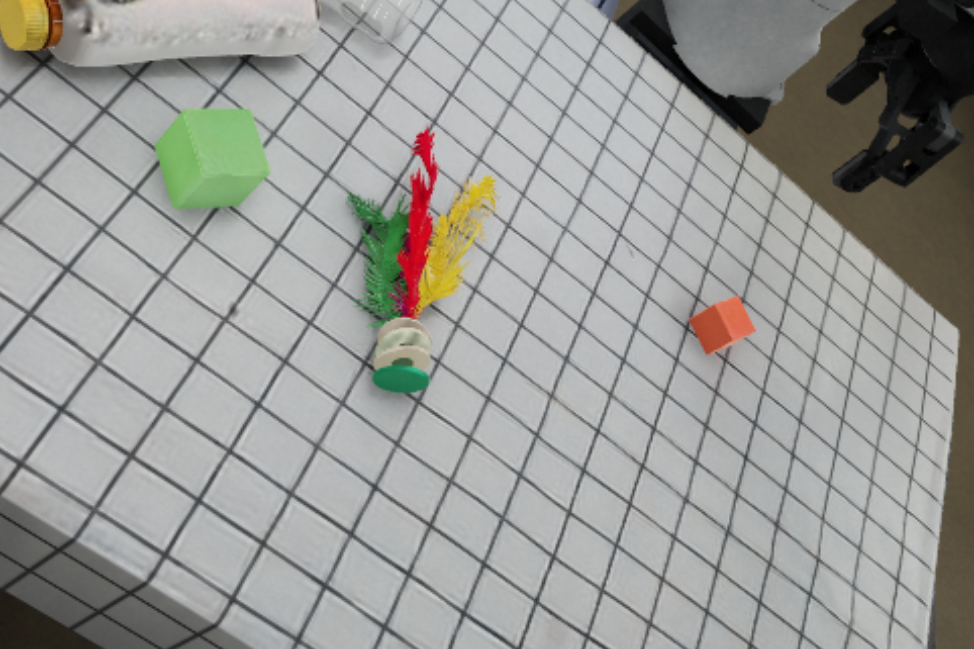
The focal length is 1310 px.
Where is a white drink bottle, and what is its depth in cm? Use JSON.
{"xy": [255, 21], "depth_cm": 91.2}
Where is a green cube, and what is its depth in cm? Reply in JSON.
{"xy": [195, 154], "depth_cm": 83.6}
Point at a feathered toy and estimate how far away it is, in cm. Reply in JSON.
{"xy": [405, 336], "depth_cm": 89.7}
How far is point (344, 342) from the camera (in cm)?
90.2
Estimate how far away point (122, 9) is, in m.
0.835
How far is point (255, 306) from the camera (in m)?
0.870
